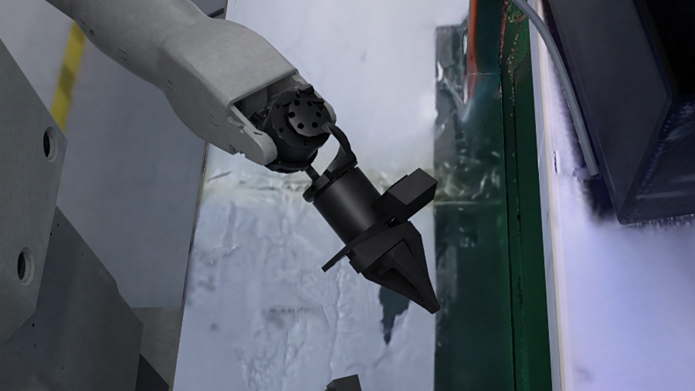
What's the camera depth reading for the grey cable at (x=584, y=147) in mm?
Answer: About 654 mm.
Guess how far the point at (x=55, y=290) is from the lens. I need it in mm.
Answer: About 954 mm.
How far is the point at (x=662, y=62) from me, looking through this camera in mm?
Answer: About 508 mm.
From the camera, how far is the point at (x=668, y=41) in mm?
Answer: About 513 mm.
